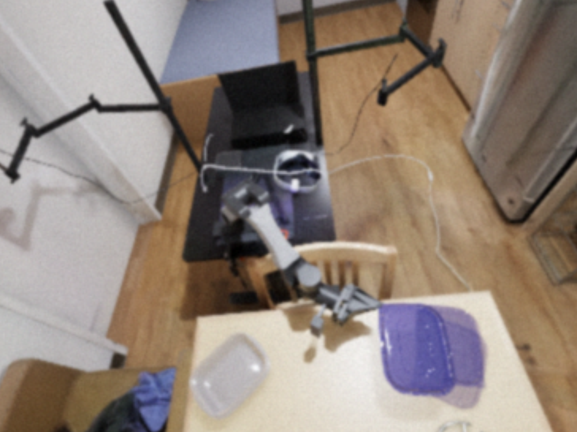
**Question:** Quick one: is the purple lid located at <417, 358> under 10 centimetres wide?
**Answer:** no

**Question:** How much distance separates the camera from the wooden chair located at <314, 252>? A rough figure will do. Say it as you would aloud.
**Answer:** ninety-eight centimetres

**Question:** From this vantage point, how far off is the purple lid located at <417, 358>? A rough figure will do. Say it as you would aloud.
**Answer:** seventy-two centimetres

